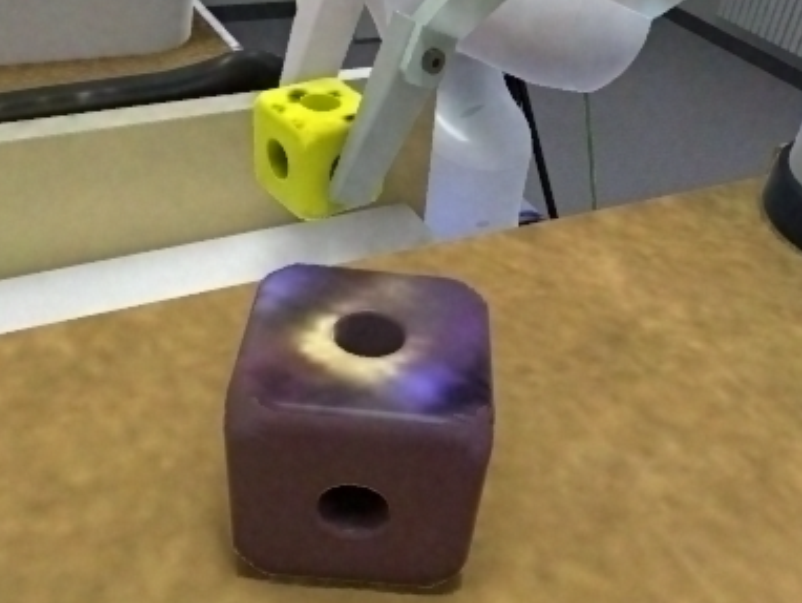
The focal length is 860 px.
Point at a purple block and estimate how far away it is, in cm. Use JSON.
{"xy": [381, 463], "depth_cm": 11.2}
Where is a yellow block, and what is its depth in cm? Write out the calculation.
Pixel: (301, 183)
Edge pixels: (307, 81), (307, 220)
Apparent size = 220 - 81 = 139 px
Real size: about 5.1 cm
Distance from the camera = focal length * real size / apparent size = 860 * 5.1 / 139 = 31.6 cm
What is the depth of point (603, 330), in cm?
18.8
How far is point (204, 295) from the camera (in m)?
0.184
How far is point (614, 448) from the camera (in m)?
0.160
